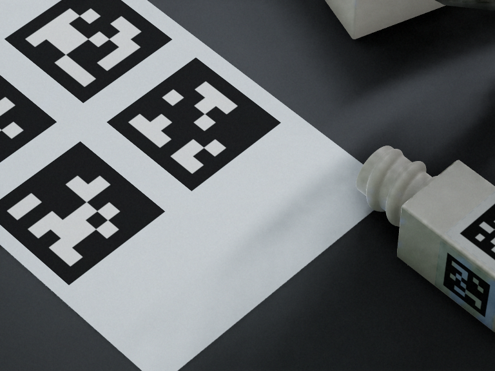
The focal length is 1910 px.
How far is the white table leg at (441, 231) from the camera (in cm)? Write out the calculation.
Actual span ≈ 4.1 cm
Edges: (413, 268), (483, 178)
Apparent span = √((483 - 413)² + (268 - 178)²) = 114 px
Depth = focal length · actual span / apparent span = 1910 · 4.1 / 114 = 68.7 cm
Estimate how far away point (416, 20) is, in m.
0.76
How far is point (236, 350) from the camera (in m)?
0.66
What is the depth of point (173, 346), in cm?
65.9
